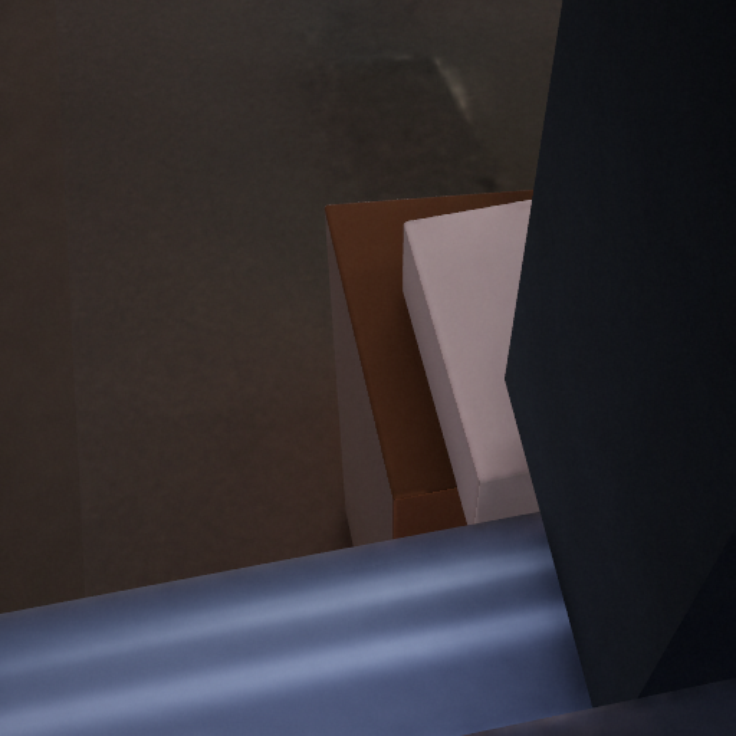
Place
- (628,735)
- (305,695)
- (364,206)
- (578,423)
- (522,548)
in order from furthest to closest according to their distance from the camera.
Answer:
(364,206) → (522,548) → (305,695) → (578,423) → (628,735)

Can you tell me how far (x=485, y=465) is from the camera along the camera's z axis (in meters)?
0.406

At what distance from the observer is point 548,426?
0.344m

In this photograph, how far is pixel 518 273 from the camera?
459mm

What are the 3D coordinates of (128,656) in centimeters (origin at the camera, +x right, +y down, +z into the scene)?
(-7.7, 9.3, 34.5)

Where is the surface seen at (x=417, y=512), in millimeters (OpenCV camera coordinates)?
(21, 63, 464)

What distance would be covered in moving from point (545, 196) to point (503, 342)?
0.134 metres

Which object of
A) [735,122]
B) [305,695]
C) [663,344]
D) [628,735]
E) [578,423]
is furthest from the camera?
[305,695]

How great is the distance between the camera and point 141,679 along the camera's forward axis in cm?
34.1

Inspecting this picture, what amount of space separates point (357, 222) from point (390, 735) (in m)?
0.276

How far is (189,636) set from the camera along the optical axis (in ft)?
1.146

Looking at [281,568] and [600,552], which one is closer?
[600,552]

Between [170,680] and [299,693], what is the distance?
0.041 metres

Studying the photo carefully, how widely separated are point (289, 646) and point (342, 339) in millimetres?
250

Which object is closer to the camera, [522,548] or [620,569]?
[620,569]

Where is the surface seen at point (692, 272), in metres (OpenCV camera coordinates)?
(0.063, -0.018, 0.208)

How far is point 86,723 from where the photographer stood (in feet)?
1.102

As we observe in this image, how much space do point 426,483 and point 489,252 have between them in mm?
104

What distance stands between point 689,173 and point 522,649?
7.69 inches

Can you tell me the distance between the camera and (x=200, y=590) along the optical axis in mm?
368

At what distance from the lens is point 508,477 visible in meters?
0.405

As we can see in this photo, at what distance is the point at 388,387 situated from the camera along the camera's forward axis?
48.3 centimetres

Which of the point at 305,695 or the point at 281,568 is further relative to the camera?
the point at 281,568
